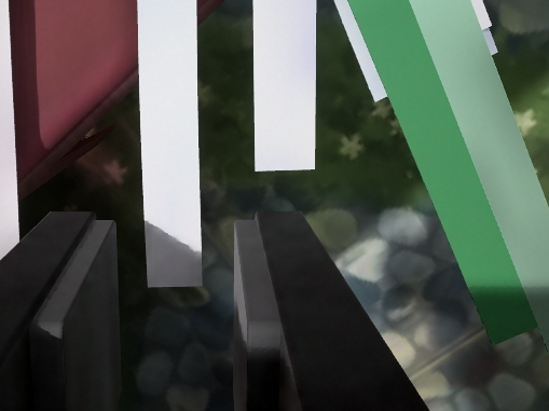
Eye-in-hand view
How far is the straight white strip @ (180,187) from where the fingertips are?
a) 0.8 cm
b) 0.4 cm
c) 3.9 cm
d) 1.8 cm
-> d
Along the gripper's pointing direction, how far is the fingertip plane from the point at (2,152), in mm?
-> 7 mm
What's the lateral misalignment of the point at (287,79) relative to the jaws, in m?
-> right 0.016 m
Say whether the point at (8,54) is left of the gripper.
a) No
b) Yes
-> b
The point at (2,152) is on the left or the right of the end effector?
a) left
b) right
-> a
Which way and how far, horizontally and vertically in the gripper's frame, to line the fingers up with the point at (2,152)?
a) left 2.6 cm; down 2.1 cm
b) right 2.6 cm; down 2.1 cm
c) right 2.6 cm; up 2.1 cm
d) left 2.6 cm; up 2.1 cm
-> d
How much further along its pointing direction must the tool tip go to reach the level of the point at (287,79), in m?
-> 0.008 m
